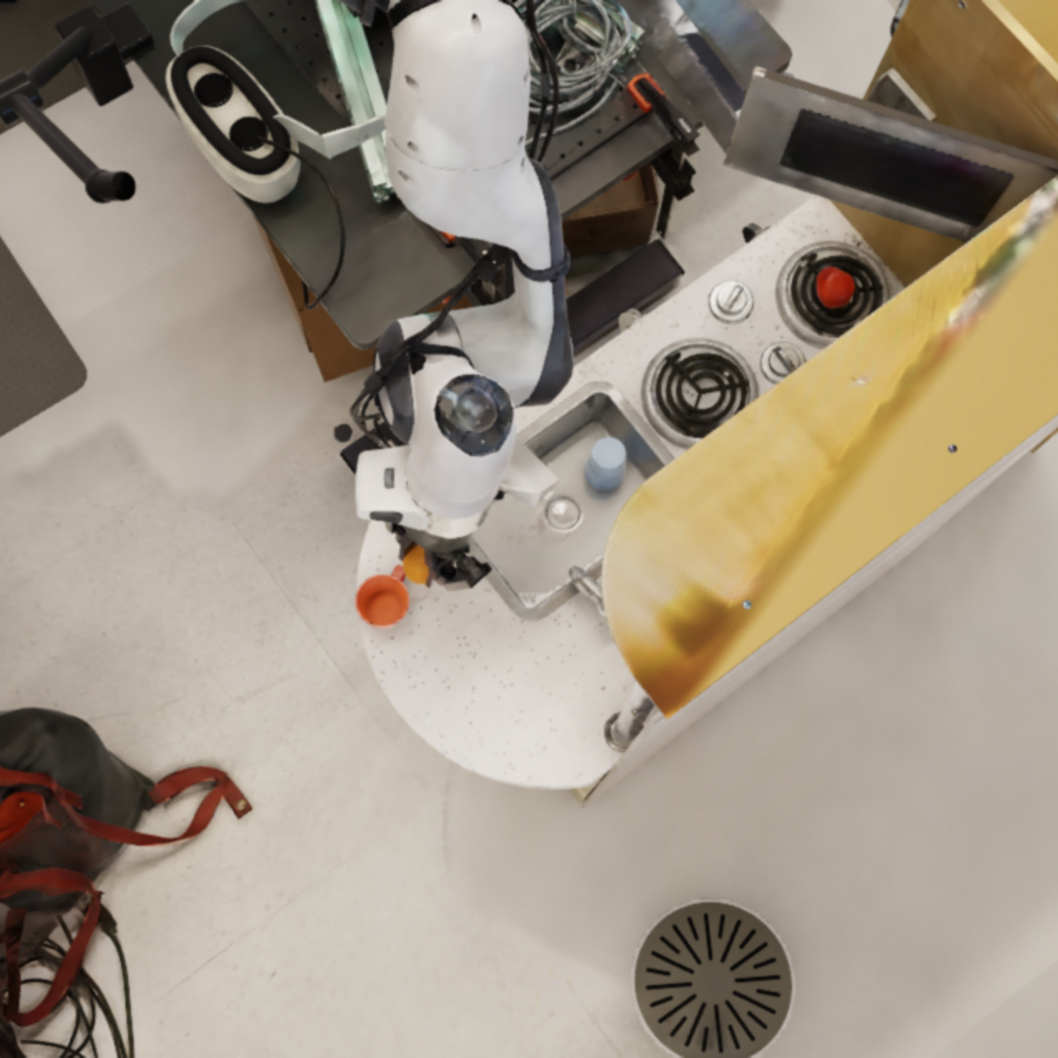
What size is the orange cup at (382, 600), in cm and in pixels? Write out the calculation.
Actual size ≈ 5.8 cm
Edges: (357, 611), (407, 590)
Size in pixels = √((407 - 357)² + (611 - 590)²) = 54 px
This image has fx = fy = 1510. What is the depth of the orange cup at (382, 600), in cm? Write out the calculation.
Depth = focal length · actual size / size in pixels = 1510 · 5.8 / 54 = 162.2 cm
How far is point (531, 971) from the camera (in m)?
2.103
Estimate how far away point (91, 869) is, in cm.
211.2
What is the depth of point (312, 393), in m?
2.307
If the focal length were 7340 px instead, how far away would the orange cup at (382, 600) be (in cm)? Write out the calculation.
Depth = focal length · actual size / size in pixels = 7340 · 5.8 / 54 = 788.4 cm
